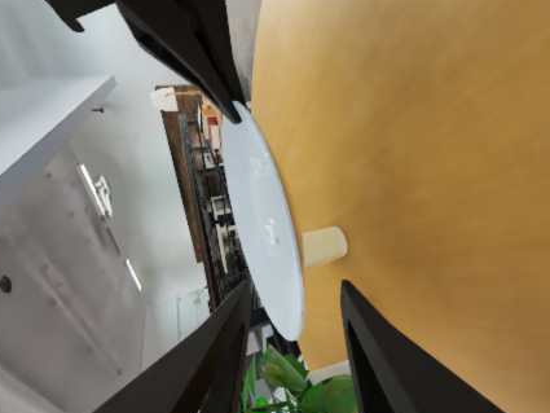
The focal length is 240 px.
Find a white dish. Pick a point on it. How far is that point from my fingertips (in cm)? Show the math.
Where the fingertips would meet: at (295, 292), depth ~ 10.6 cm
White dish: at (258, 196), depth ~ 19.1 cm
Forward = object depth - fingertip depth = 19.1 - 10.6 = 8.5 cm
Right of the fingertips ~ -2.8 cm
Down from the fingertips ~ -3.7 cm
Distance = sqrt(forward**2 + right**2 + down**2) = sqrt(8.5**2 + (-2.8)**2 + (-3.7)**2) = 9.7 cm
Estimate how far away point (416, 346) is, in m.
0.060
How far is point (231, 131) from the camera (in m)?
0.188
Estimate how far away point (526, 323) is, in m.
0.171
